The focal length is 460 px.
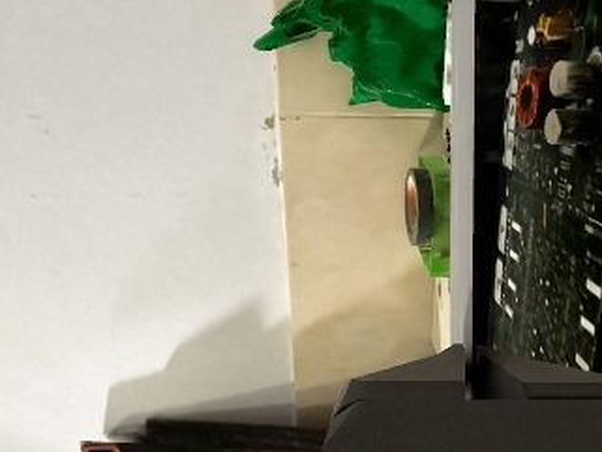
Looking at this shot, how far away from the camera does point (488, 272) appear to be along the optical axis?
38.8 cm

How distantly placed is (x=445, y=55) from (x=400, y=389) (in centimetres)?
53.6

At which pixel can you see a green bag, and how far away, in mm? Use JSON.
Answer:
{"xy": [396, 59], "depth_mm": 551}

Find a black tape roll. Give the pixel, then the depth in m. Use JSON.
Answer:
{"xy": [421, 197], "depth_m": 0.563}

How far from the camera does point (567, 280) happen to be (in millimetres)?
251

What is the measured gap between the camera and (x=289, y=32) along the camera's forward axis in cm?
56.2

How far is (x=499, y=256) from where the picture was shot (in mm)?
366

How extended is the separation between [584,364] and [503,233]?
5.51 inches

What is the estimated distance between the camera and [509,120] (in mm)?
332

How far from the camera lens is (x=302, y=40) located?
59.2 cm

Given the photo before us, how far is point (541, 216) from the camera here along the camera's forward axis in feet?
0.930

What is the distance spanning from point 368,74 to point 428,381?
1.736ft

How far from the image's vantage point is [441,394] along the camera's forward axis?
0.066 metres

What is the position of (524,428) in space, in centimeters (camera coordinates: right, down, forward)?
(3.0, 2.8, 5.8)

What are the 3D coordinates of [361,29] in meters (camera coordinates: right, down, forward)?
(0.072, -0.234, 0.544)
